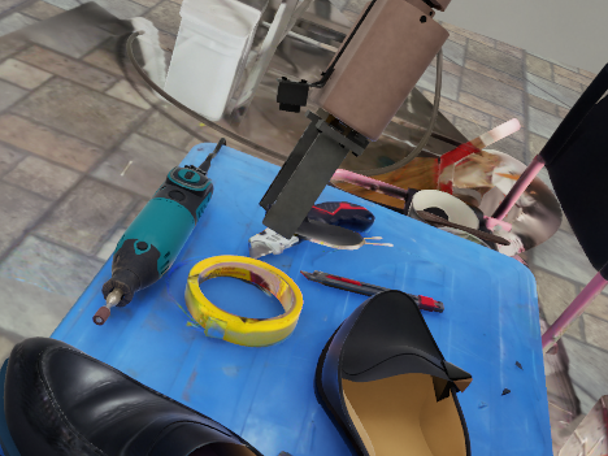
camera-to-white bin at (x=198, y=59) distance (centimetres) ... 206.8
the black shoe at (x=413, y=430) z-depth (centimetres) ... 64.6
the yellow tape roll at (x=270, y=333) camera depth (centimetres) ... 69.7
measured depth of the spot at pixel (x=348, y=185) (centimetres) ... 207.1
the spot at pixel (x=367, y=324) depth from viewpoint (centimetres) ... 69.1
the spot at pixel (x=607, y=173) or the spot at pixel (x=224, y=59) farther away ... spot at pixel (x=224, y=59)
